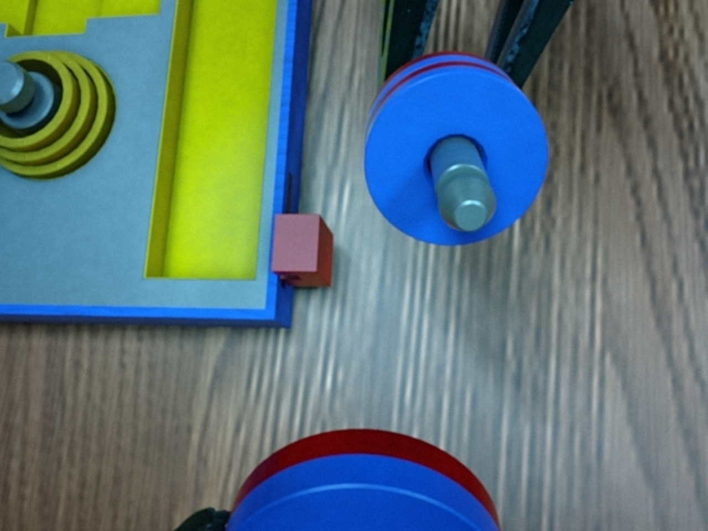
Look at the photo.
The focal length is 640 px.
- Say how far the red-blue ring seen at <508, 147> is from the rod seen at <466, 200>. Report lengths in m.
- 0.030m
- Does the red-blue ring seen at <508, 147> or the rod seen at <466, 200> sit farther from the camera?
- the red-blue ring
- I need to know if the point at <306, 105> is closer than 0.58m to the camera.
- yep
- Give the depth of the point at <700, 241> relative to the camera. Report lengths in m.
- 0.249m
- Measure the straight-line distance from the point at <88, 266> to the point at <599, 511>. Report lengths in m.
- 0.218m
- Depth reading at the point at <599, 511>? Report lengths in m.
- 0.233m
